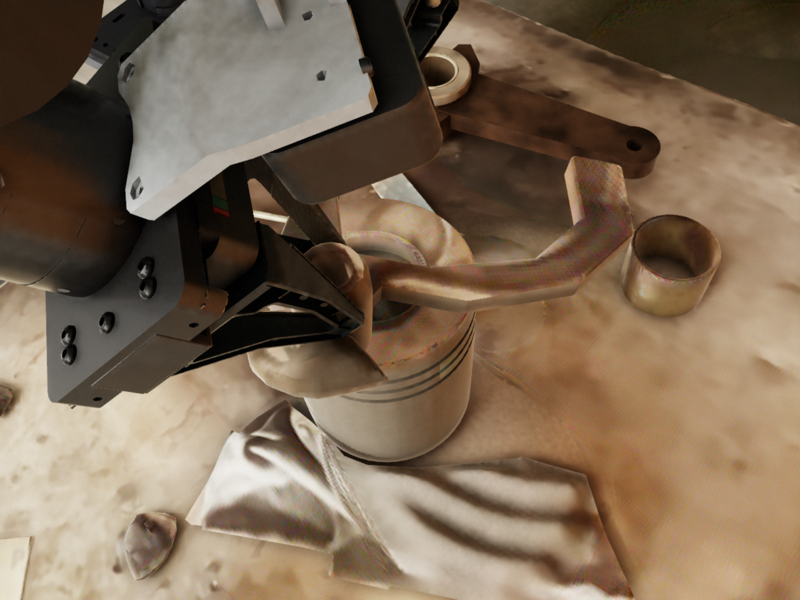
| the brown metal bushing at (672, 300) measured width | 5.9cm |
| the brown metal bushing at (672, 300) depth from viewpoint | 51.6cm |
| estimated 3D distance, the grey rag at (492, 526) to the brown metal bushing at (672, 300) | 20.3cm |
